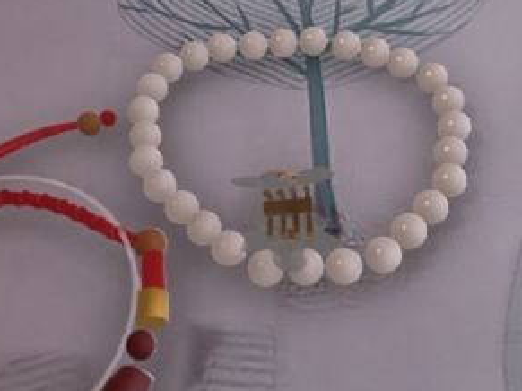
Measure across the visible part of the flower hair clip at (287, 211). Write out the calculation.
True span ~ 2.1 cm
Opposite edges: (282, 170), (295, 272)
Span in the image = sqrt((295 - 282)**2 + (272 - 170)**2) = 103 px
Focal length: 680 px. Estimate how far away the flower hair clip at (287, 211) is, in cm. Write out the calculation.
Distance = focal length * true span / span in the image = 680 * 2.1 / 103 = 13.9 cm
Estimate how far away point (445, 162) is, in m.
0.147
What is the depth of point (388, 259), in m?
0.132
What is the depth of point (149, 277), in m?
0.126
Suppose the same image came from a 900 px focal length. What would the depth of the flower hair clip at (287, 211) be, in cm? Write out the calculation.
Distance = focal length * true span / span in the image = 900 * 2.1 / 103 = 18.3 cm
